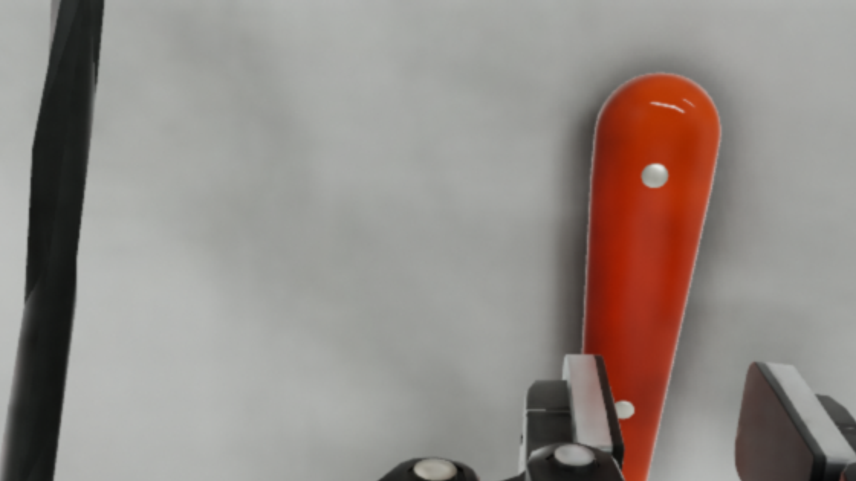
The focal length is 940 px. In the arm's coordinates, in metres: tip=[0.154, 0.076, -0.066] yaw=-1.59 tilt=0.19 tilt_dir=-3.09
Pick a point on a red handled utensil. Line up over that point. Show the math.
Red handled utensil: at (642, 147)
Going straight down, the gripper lands at: (655, 358)
Error right in the image: about -0.008 m
Error up in the image: about 0.043 m
Image right, in the arm's axes = (cos(yaw), sin(yaw)) = (cos(-1.59), sin(-1.59)) = (-0.019, -1.000)
Image up, in the arm's axes = (-sin(yaw), cos(yaw)) = (1.000, -0.019)
Move = error right * image right + error up * image up = -0.008 * (-0.019, -1.000) + 0.043 * (1.000, -0.019) = (0.043, 0.007) m
New position = tip + move = (0.154, 0.076) + (0.043, 0.007) = (0.197, 0.083) m
Length of the move = sqrt(0.043^2 + 0.007^2) = 0.044 m
Lined up to begin with (within 0.02 m)? 0.044 >= 0.02, so no
